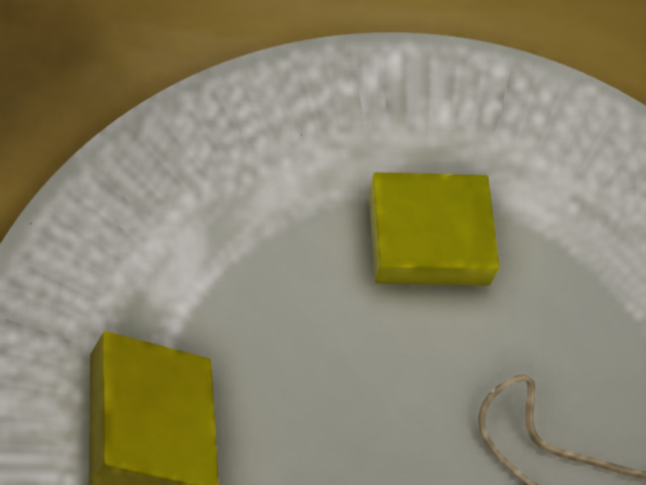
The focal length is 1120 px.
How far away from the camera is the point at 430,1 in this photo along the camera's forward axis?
0.346 m

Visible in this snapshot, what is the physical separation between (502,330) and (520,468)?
3.7 cm

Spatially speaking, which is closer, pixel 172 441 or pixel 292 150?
pixel 172 441

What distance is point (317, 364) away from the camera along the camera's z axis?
282 mm

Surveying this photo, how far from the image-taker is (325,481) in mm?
268

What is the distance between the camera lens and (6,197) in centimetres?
29.8

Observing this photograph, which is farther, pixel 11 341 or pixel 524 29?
pixel 524 29

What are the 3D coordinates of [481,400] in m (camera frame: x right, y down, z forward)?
(0.040, 0.040, 0.282)

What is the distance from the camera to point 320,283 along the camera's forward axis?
293 millimetres

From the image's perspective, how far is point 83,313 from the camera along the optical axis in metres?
0.271

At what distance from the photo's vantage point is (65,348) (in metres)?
0.265

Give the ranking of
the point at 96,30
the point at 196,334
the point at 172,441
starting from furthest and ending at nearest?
the point at 96,30, the point at 196,334, the point at 172,441

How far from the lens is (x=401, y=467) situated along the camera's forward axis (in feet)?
0.891

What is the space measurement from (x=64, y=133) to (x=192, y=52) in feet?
0.149

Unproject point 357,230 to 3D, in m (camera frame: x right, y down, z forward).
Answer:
(0.009, -0.003, 0.302)

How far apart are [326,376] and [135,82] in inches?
4.07

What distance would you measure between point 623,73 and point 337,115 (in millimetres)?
94
